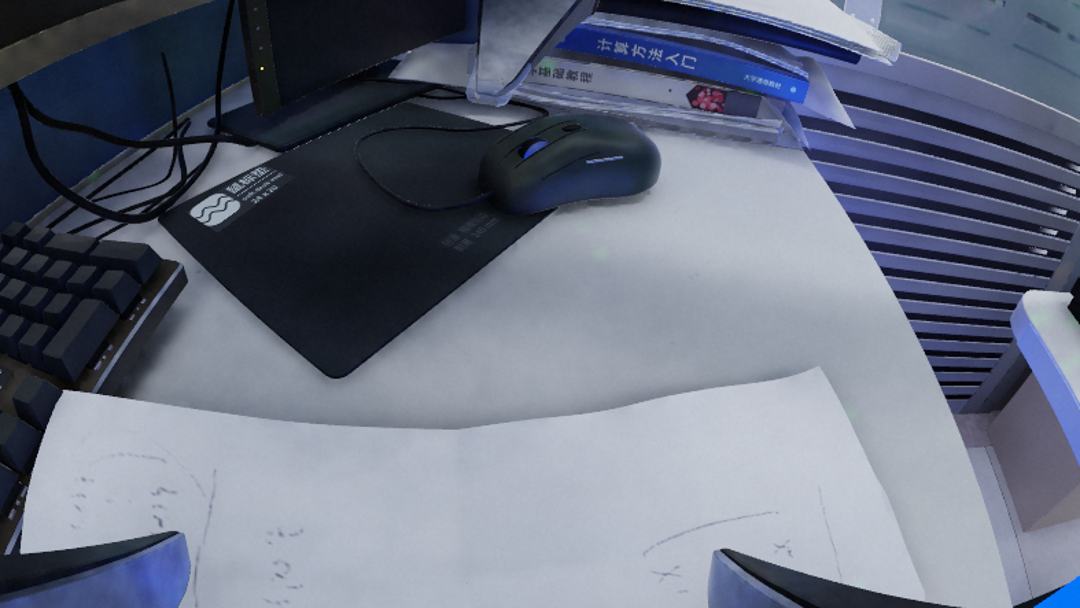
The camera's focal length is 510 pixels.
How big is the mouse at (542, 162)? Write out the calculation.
True span ≈ 11.2 cm
Edge pixels: (477, 174), (655, 144)
Span in the image = sqrt((655 - 477)^2 + (174 - 144)^2) = 181 px
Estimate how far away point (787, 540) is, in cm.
12.5
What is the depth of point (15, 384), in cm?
13.6
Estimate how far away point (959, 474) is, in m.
0.14
